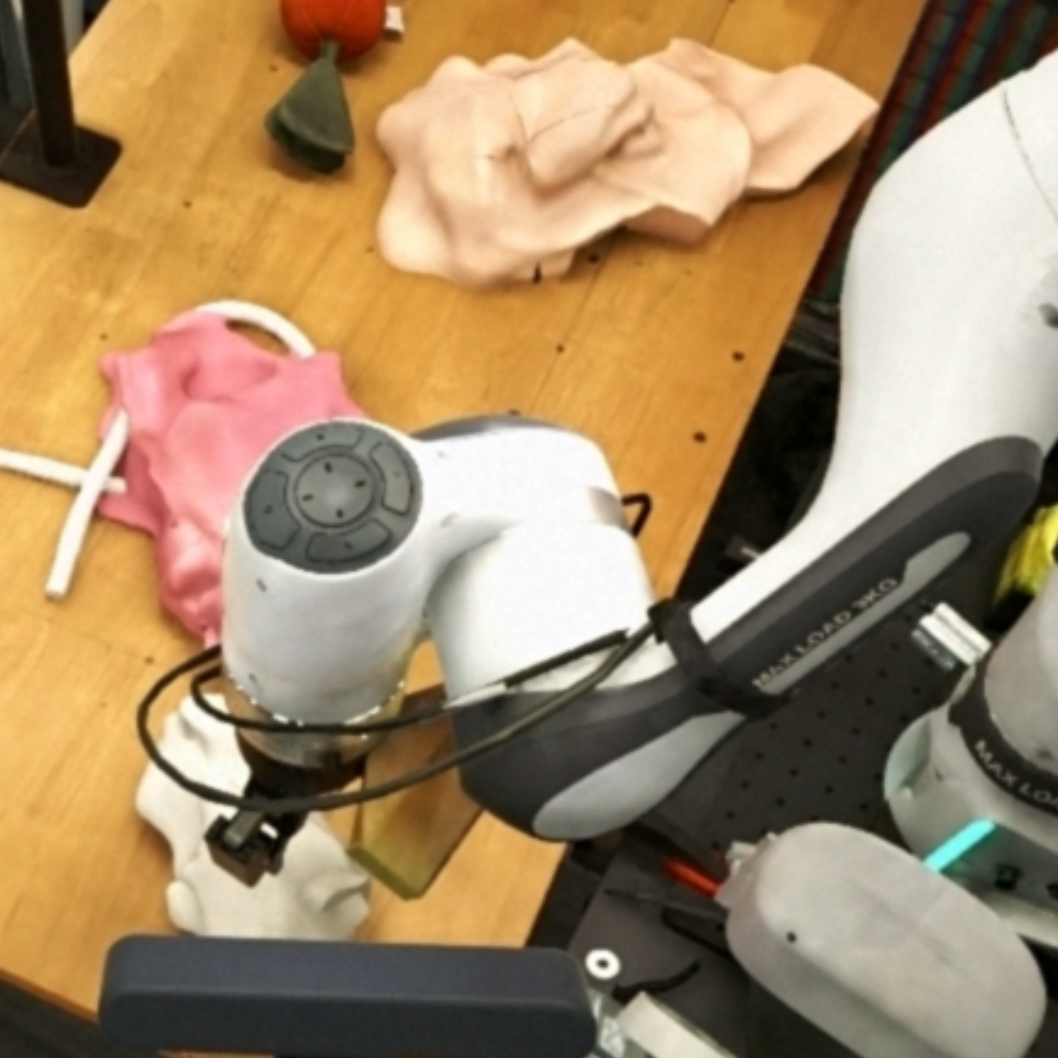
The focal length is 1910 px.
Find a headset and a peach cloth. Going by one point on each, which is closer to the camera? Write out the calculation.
Headset: pixel (951, 1027), depth ≈ 102.7 cm
Peach cloth: pixel (641, 135), depth ≈ 138.4 cm
Compare the depths: 102.7 < 138.4
Closer: headset
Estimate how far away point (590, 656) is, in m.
0.756
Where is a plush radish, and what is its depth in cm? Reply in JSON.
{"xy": [313, 8], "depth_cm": 145.5}
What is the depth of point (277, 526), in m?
0.754
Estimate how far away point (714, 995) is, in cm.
125.7
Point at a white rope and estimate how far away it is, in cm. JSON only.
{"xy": [113, 453], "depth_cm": 130.7}
